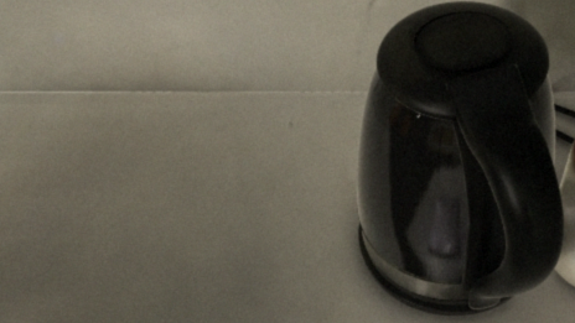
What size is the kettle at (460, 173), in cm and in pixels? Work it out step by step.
Actual size ~ 23.7 cm
Edges: (460, 1), (460, 299)
Apparent size = 299 - 1 = 298 px
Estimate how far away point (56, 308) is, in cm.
61.5
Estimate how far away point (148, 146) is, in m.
0.733
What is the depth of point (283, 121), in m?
0.727
